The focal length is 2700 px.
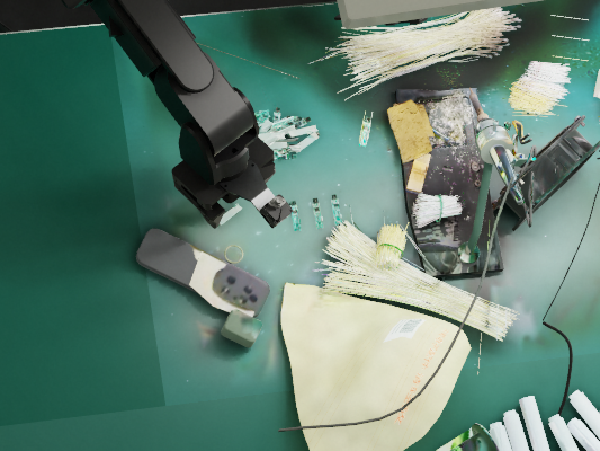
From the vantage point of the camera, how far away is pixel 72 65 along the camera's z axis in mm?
3160

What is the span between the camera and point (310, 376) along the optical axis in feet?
10.095

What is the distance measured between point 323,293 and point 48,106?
0.387 metres

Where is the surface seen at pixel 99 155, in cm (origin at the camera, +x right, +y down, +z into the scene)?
(-23.3, -8.2, 313.5)

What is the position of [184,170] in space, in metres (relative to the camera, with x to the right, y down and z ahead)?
(-0.130, -0.061, 3.020)

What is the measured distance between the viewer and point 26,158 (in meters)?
3.119

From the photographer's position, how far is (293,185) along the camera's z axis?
3162 mm

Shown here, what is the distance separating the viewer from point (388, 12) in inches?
104.29

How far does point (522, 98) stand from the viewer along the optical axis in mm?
3235

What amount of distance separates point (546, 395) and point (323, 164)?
1.231 ft

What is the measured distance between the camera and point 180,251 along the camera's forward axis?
310.5 centimetres

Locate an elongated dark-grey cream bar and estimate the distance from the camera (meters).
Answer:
(215, 284), 3.101 meters

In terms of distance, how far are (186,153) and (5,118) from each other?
0.265 metres

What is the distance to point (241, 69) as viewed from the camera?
3192mm

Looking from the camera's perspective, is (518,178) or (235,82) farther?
(235,82)

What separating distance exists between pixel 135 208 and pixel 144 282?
3.52 inches

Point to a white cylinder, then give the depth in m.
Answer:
(580, 427), 3.115 m
